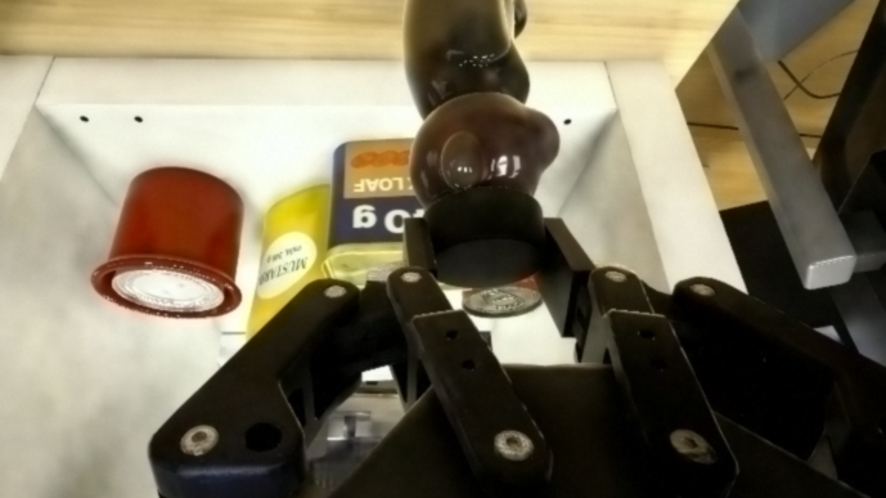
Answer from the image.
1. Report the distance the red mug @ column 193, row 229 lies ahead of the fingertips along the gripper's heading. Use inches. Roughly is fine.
~6 inches
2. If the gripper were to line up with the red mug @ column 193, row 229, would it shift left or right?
left
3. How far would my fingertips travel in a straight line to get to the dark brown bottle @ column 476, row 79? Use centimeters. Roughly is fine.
~5 centimeters
